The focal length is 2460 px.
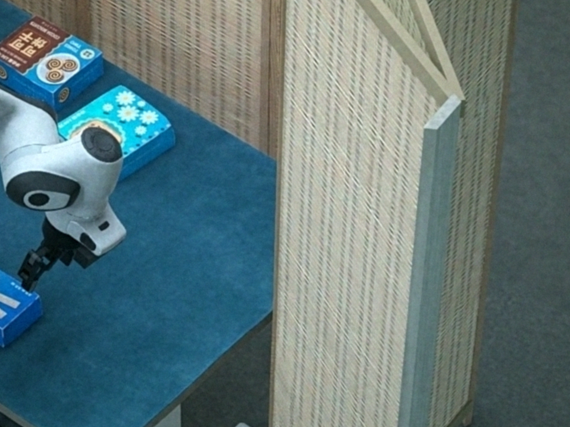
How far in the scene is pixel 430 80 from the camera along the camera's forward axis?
3.095 metres

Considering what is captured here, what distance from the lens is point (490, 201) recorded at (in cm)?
440.2

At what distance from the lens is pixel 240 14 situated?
4.622m

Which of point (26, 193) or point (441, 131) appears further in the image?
point (26, 193)

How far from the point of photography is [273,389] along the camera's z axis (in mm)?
4101

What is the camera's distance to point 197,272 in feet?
13.618

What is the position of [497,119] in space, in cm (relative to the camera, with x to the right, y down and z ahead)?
(36.8, -16.3, 425.2)

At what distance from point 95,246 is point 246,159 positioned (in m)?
0.613

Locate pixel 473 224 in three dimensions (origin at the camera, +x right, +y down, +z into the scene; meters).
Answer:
(0.335, 0.020, 4.380)

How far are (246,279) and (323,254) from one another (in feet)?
1.582

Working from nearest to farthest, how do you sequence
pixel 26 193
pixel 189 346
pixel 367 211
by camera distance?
pixel 367 211 < pixel 26 193 < pixel 189 346

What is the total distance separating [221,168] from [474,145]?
450mm

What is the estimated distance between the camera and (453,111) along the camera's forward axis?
3.046 m

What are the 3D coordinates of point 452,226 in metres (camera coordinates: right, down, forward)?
(0.291, 0.023, 4.286)

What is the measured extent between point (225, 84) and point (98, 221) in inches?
40.86

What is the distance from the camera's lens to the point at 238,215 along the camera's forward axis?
424.1 cm

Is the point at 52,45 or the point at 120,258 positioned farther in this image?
the point at 52,45

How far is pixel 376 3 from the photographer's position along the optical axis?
125.08 inches

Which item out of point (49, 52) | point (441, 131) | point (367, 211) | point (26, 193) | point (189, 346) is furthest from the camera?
point (49, 52)

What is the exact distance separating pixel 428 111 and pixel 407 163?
0.457ft

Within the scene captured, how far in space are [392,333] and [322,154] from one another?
0.276 m

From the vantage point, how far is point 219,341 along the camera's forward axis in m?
4.048
